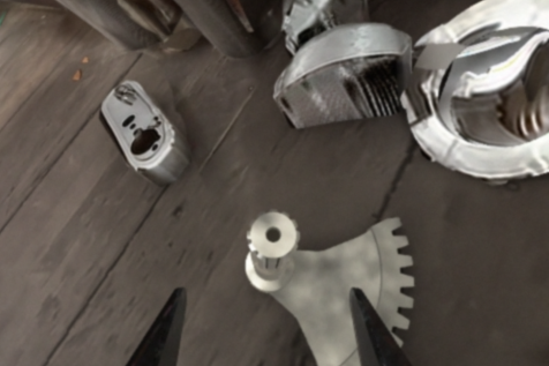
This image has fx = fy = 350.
Operator: I'd like to know the width of the grey oval cover at <151, 126>. Report lengths in centimeters. Use a full sentence.
Robot: The real-world width of the grey oval cover at <151, 126> is close to 5.2 cm.
Operator: The grey toothed gear shaft at <288, 275> and the grey oval cover at <151, 126>: distance in centimeters? Use a full sentence.
Robot: The segment joining the grey toothed gear shaft at <288, 275> and the grey oval cover at <151, 126> has a length of 18.6 cm.
